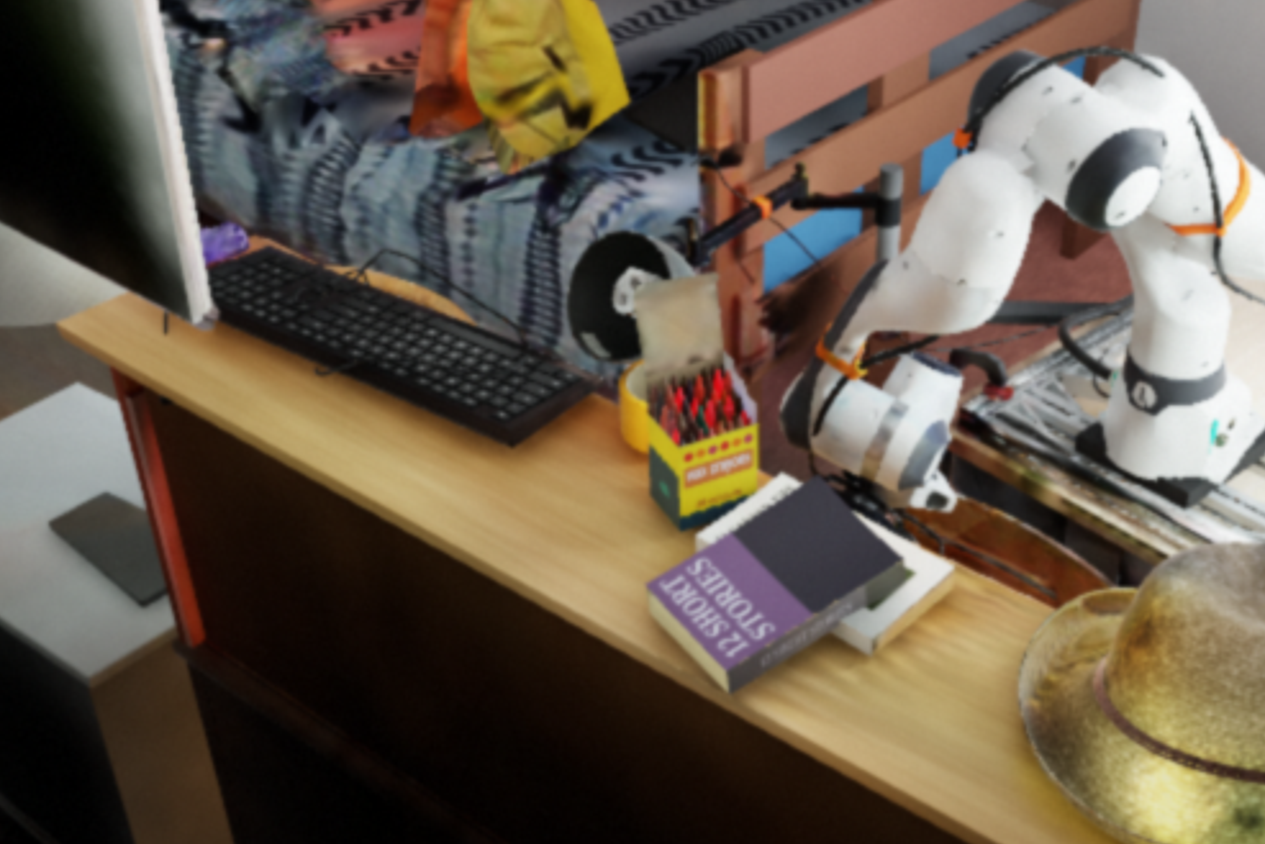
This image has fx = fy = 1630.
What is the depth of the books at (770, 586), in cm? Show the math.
Actual size ~ 17.1 cm
Edges: (682, 643), (867, 525)
Apparent size = sqrt((867 - 682)**2 + (643 - 525)**2) = 219 px
Distance from the camera = focal length * actual size / apparent size = 1630 * 17.1 / 219 = 127.3 cm
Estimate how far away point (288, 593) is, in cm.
165.0
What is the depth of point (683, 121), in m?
3.369
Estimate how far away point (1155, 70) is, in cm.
159.6
